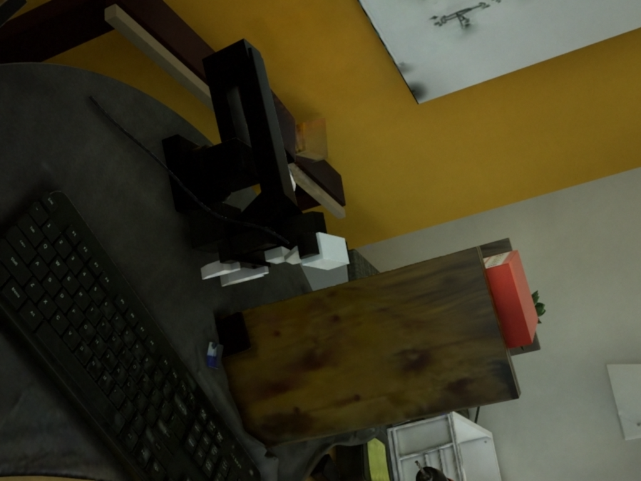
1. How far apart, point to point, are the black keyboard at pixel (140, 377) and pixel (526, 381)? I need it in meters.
1.74
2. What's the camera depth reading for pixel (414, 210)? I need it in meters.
2.51
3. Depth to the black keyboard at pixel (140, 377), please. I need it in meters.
0.74
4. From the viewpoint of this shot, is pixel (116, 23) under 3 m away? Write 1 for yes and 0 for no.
1
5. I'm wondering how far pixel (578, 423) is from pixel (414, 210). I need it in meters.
0.84
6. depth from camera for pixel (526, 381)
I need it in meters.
2.26
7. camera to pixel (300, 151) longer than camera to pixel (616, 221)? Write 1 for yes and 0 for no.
0
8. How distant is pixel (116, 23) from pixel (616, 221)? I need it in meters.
1.69
